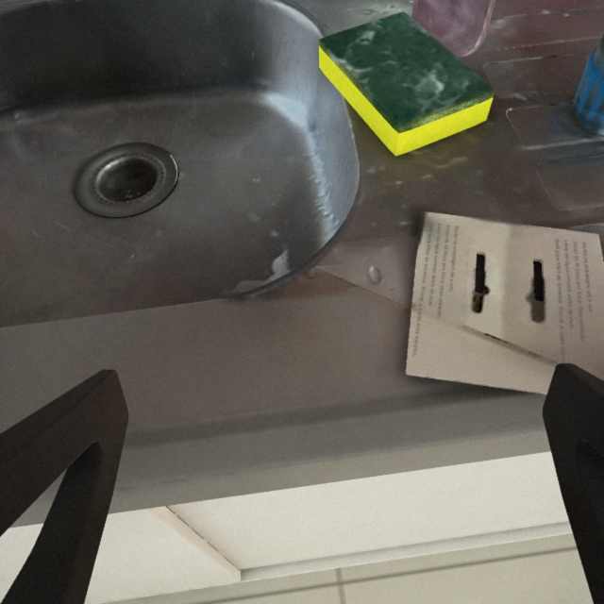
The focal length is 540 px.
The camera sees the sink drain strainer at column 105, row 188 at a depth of 51.4 centimetres.
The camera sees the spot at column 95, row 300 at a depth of 43.0 centimetres.
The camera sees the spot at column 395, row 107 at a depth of 35.3 centimetres.
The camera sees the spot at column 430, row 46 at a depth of 38.8 centimetres.
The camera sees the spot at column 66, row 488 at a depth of 10.2 centimetres.
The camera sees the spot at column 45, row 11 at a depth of 49.5 centimetres.
